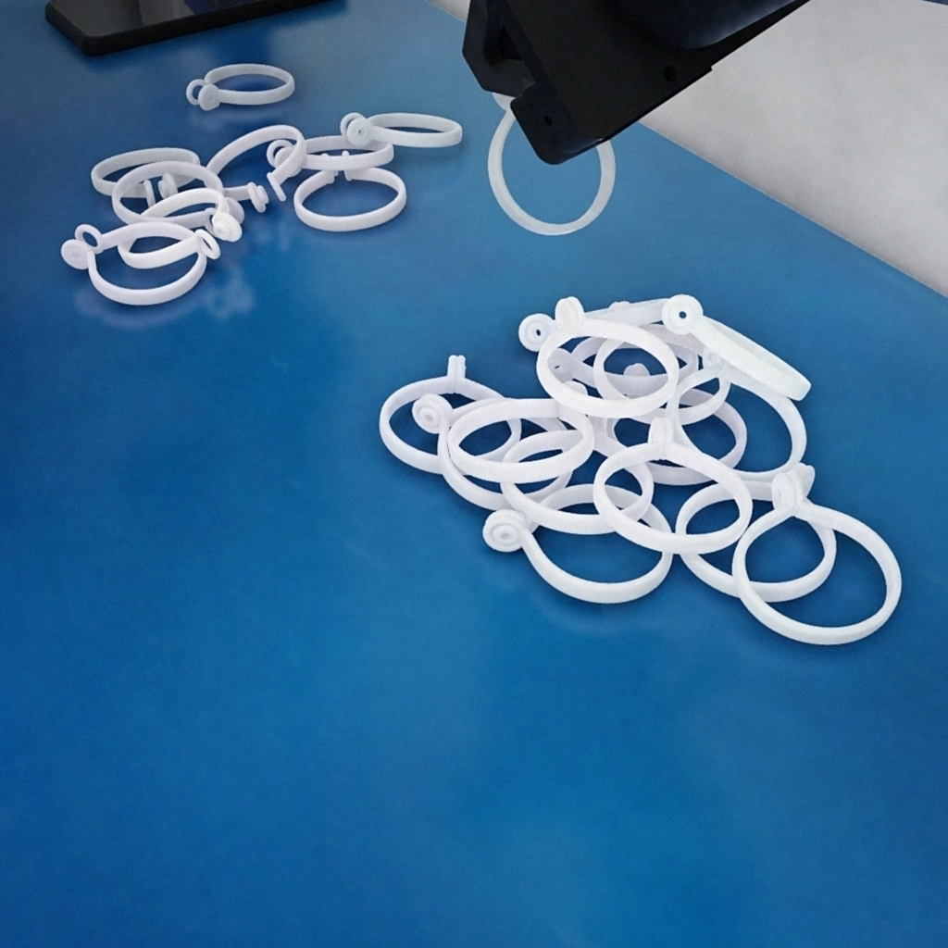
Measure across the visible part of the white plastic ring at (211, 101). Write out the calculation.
Physical size: about 5.4 cm
Edges: (187, 91), (293, 79)
Size in the image = sqrt((293 - 187)^2 + (91 - 79)^2) = 107 px
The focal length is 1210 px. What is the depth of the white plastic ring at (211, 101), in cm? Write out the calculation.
Depth = focal length * physical size / size in the image = 1210 * 5.4 / 107 = 61.1 cm
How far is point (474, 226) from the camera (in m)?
0.506
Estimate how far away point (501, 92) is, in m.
0.372
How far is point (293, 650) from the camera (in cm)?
32.6
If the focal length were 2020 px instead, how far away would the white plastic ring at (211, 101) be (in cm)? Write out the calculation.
Depth = focal length * physical size / size in the image = 2020 * 5.4 / 107 = 101.9 cm
